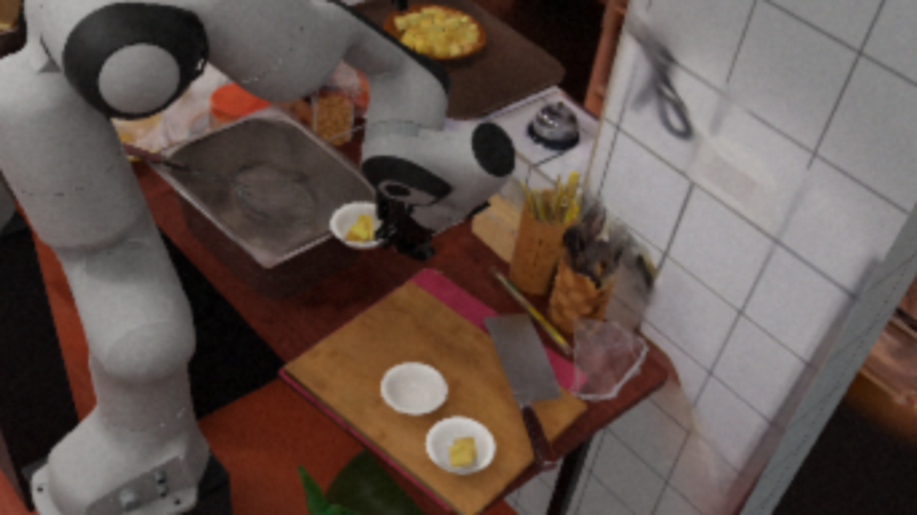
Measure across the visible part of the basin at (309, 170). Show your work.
True size ≈ 32.4 cm
Edges: (227, 123), (324, 281)
Size in pixels = √((324 − 227)² + (281 − 123)²) = 185 px
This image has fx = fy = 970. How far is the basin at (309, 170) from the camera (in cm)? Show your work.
Distance from the camera = focal length × true size / size in pixels = 970 × 32.4 / 185 = 169.9 cm
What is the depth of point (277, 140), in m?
1.704
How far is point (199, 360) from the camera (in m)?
2.130
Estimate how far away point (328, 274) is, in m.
1.587
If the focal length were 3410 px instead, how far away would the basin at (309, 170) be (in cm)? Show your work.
Distance from the camera = focal length × true size / size in pixels = 3410 × 32.4 / 185 = 597.2 cm
